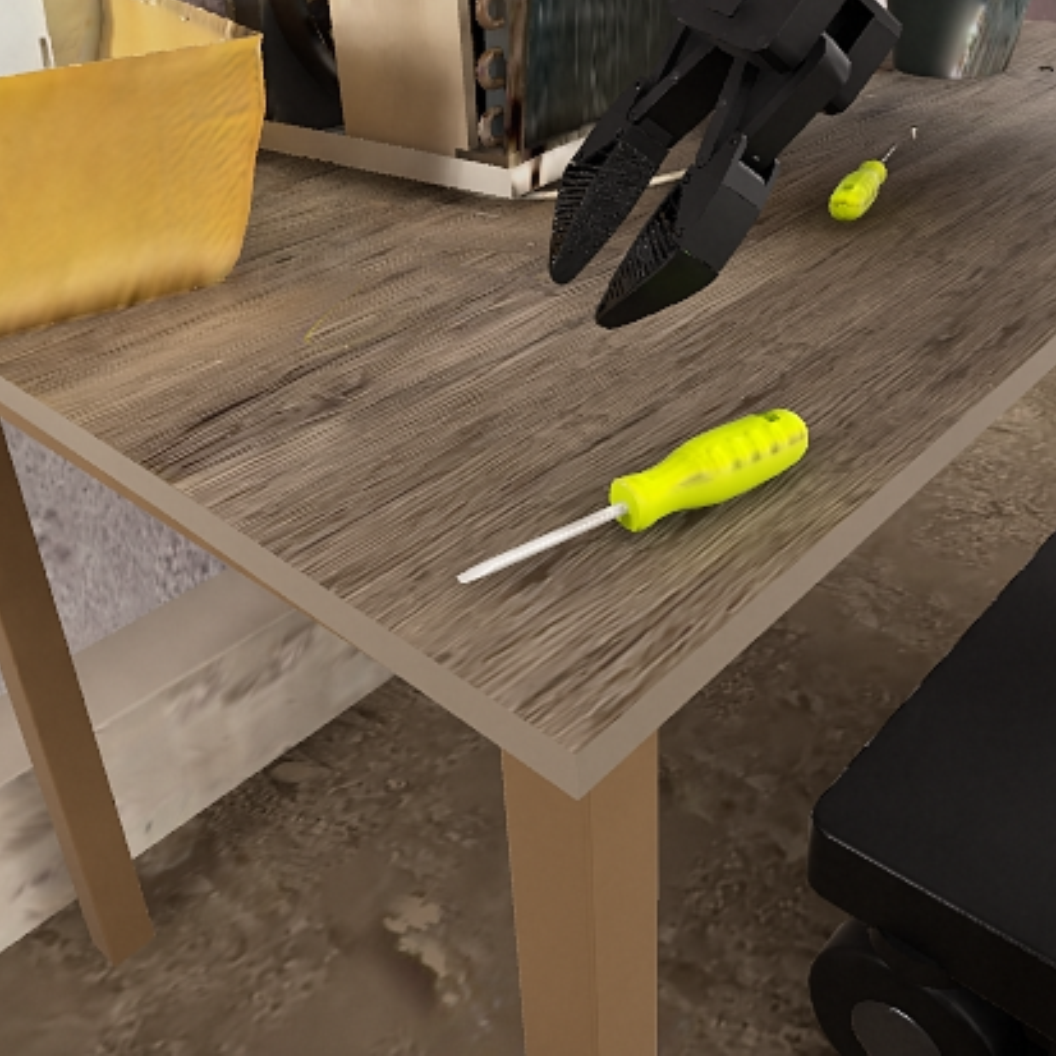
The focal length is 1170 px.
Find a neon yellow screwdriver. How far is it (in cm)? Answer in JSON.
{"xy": [778, 435], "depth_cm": 48.1}
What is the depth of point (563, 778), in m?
0.376
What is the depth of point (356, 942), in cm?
118.7
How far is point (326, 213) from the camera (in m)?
0.845
